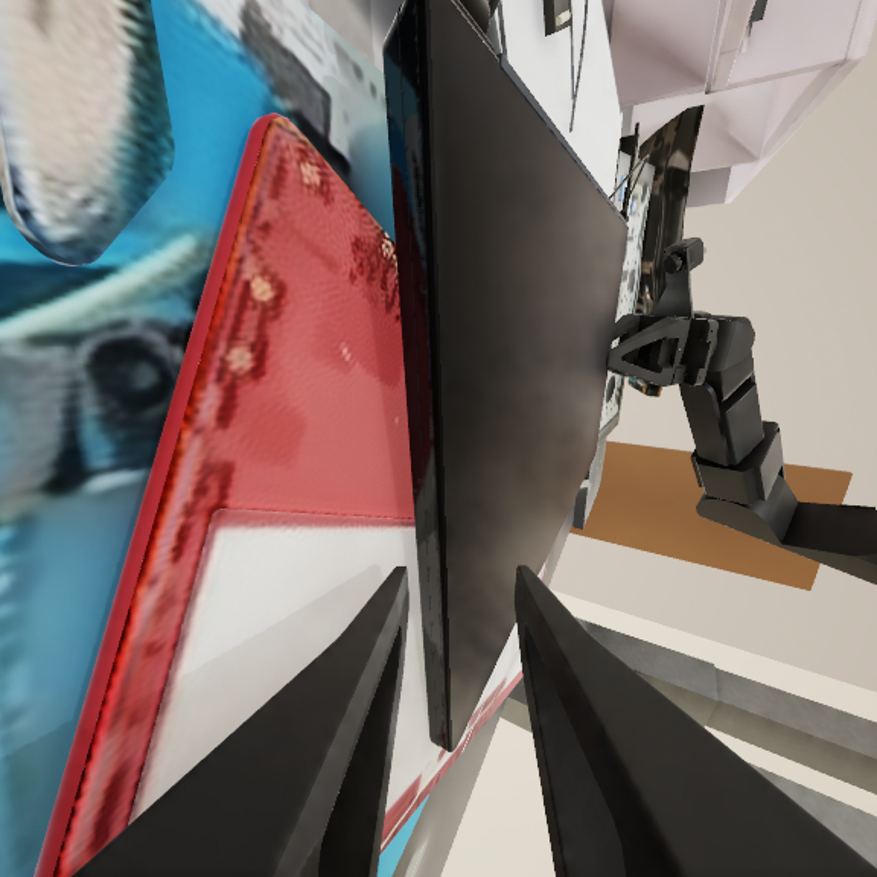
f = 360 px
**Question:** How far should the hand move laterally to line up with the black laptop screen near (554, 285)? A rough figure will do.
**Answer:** Right 4 centimetres.

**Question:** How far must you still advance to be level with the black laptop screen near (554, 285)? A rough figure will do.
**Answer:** 10 centimetres.

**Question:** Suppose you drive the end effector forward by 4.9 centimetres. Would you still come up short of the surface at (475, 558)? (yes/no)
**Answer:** No.

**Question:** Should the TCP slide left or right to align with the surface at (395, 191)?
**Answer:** Left.

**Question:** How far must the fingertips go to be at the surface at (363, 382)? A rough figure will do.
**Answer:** 6 centimetres.

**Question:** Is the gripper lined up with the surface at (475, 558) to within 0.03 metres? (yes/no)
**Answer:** Yes.

